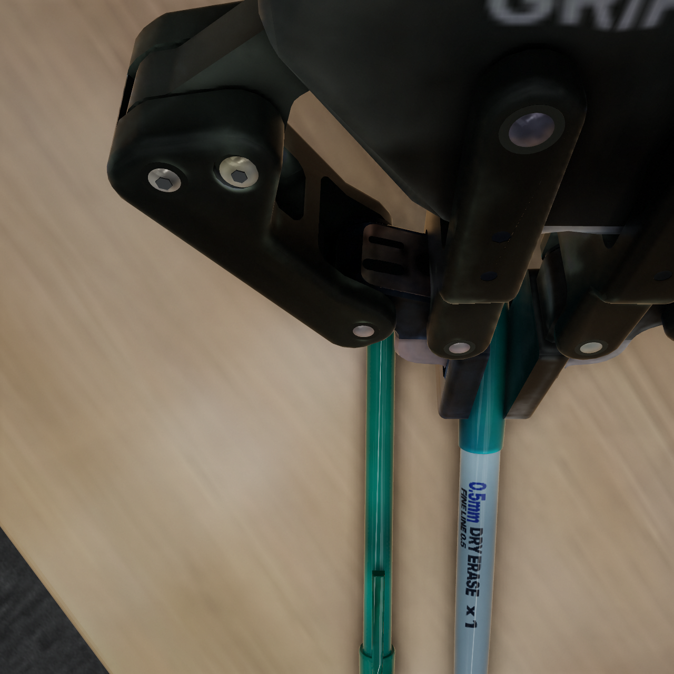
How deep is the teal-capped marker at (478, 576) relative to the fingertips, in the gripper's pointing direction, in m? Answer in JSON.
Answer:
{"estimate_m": 0.027}
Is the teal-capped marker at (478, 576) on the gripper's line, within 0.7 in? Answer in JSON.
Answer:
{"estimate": false}
